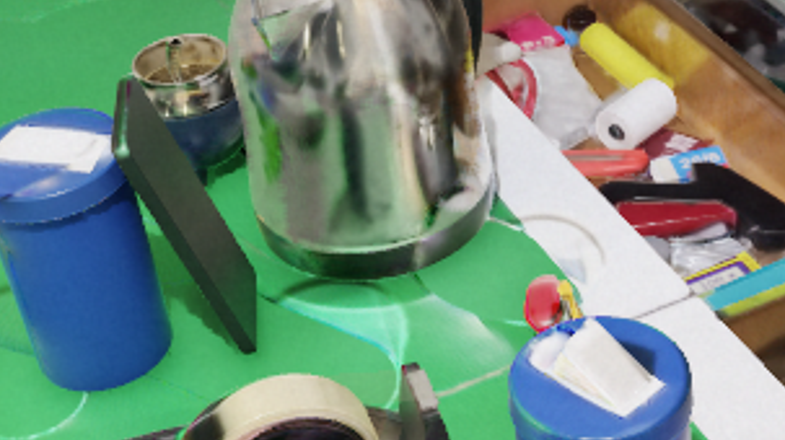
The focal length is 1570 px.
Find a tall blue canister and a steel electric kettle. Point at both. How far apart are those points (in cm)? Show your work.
Tall blue canister: pixel (102, 342), depth ~ 89.6 cm
Steel electric kettle: pixel (376, 166), depth ~ 93.0 cm
Gap in the image plane ~ 18.6 cm
Depth gap = 93.0 - 89.6 = 3.4 cm
Distance = sqrt(gap in the image plane**2 + depth gap**2) = sqrt(18.6**2 + 3.4**2) = 18.9 cm
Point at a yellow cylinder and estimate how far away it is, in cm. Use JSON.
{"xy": [597, 47], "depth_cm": 134.5}
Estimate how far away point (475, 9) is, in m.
1.06
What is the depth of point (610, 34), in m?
1.35
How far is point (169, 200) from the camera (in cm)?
87.1
